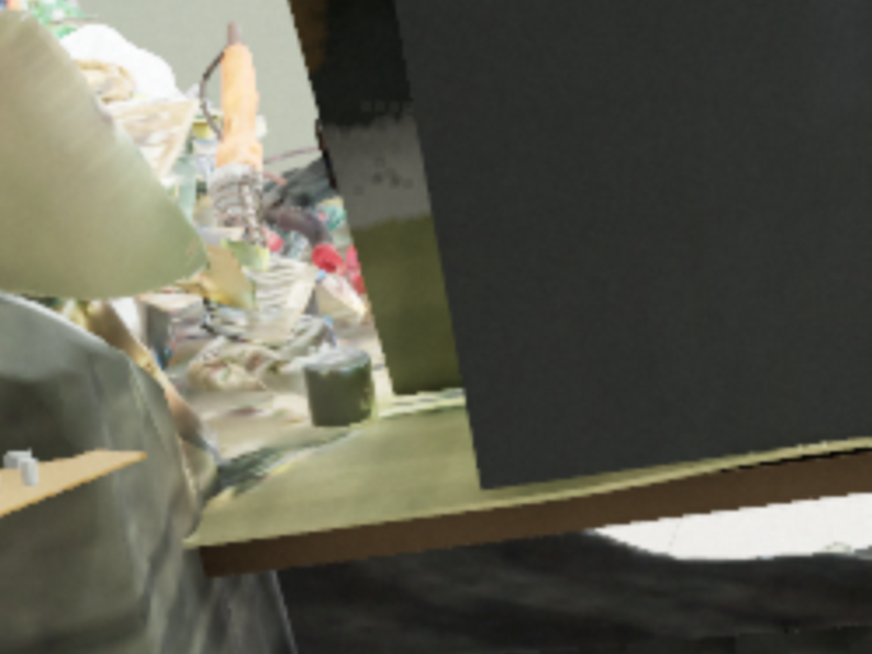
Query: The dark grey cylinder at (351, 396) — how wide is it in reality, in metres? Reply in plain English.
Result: To grasp the dark grey cylinder at (351, 396), the gripper must open about 0.04 metres.
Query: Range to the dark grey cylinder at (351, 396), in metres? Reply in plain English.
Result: In this image, the depth of the dark grey cylinder at (351, 396) is roughly 2.31 metres.
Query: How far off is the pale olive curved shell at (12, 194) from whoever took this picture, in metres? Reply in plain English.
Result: The distance from the camera to the pale olive curved shell at (12, 194) is 2.11 metres.
